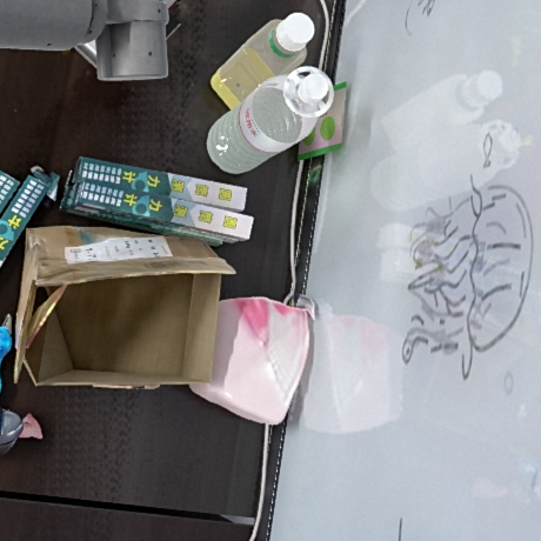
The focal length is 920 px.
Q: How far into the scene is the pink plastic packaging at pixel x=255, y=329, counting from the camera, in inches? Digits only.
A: 46.8
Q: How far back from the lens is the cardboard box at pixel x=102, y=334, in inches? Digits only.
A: 48.1
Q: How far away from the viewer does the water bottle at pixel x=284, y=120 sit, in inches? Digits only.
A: 41.7
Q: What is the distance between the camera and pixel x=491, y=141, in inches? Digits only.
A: 34.7
